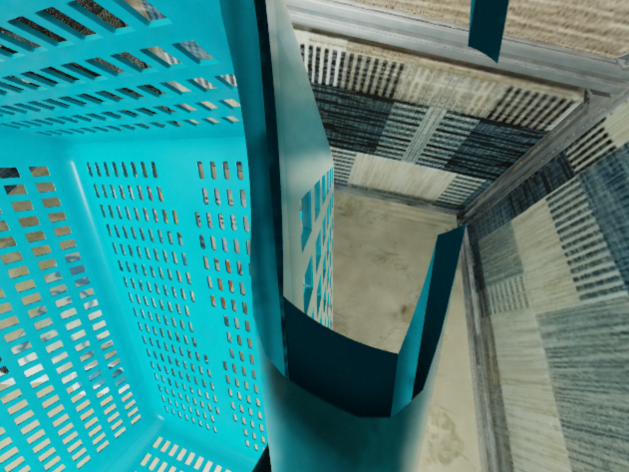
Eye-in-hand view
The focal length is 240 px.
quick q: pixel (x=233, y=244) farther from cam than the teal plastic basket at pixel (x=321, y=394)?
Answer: yes
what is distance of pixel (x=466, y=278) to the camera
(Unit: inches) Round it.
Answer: 24 in
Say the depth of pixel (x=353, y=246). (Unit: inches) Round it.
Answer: 23 in
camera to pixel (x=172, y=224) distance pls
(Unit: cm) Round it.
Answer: 16 cm
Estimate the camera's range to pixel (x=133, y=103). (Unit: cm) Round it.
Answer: 9 cm
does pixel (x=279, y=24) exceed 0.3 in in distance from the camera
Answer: yes
